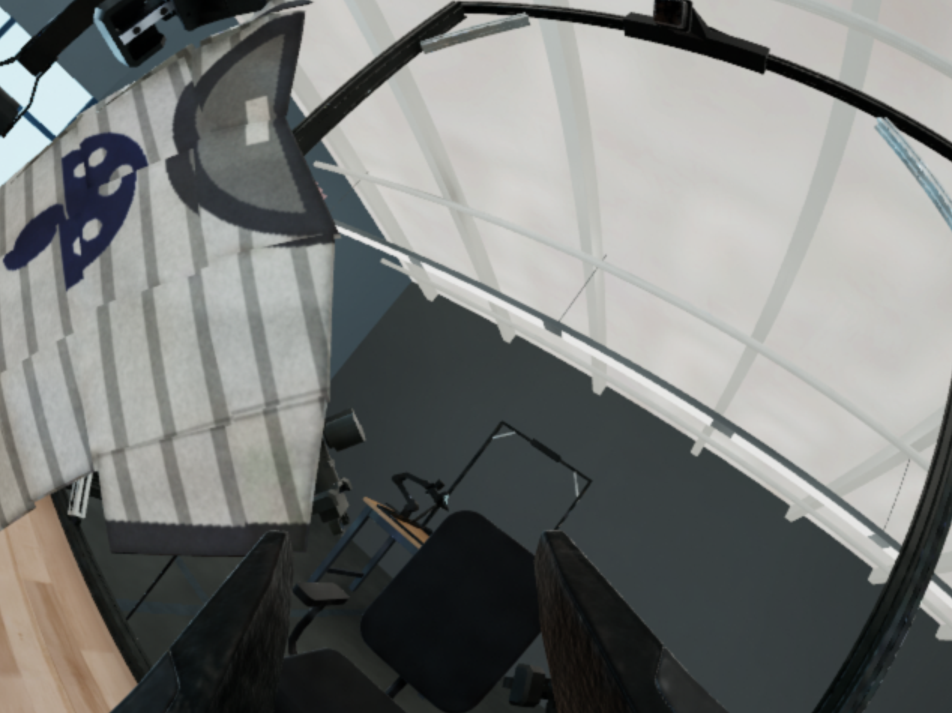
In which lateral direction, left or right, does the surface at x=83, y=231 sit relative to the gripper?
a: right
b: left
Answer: b
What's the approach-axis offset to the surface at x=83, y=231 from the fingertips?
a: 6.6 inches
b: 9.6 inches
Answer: a
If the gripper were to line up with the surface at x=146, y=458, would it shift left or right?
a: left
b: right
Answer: a
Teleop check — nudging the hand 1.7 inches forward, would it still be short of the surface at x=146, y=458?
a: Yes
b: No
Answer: a
